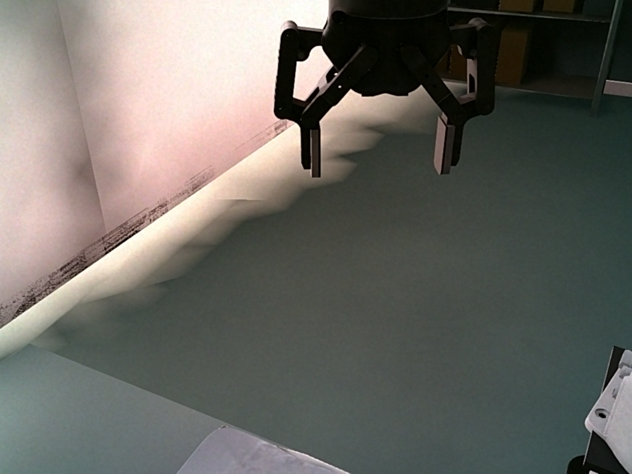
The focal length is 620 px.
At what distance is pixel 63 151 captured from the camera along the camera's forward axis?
2.028 m

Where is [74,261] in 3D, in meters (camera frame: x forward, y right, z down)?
(2.185, -0.853, 0.088)

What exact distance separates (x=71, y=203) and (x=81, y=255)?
0.205 meters

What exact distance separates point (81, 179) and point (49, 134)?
216 mm

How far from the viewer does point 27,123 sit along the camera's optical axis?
1879 millimetres

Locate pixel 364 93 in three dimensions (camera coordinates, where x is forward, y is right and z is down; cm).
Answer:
(40.9, 3.2, -9.5)

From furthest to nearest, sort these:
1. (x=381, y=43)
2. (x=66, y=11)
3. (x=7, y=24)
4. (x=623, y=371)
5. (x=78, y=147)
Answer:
(x=78, y=147) > (x=66, y=11) > (x=7, y=24) > (x=623, y=371) > (x=381, y=43)

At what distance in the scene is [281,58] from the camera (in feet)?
1.286

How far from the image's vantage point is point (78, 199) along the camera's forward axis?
2134mm

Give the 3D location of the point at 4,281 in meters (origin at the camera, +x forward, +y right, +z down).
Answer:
(1.932, -0.974, 0.140)

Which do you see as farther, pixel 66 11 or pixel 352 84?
pixel 66 11

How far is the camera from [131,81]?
2.239 metres

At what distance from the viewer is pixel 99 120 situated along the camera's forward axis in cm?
214.2

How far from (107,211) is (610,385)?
6.345ft

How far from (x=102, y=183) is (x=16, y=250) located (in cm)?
40.1

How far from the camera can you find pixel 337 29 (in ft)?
1.266

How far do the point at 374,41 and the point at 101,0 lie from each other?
1913mm

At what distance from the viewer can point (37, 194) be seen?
197.4 cm

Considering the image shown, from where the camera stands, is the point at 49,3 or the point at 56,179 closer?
the point at 49,3

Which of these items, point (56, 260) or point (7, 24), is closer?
point (7, 24)

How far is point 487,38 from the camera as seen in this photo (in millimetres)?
391

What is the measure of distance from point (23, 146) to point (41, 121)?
100mm

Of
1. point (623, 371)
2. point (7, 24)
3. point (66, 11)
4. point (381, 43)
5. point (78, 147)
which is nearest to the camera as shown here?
point (381, 43)
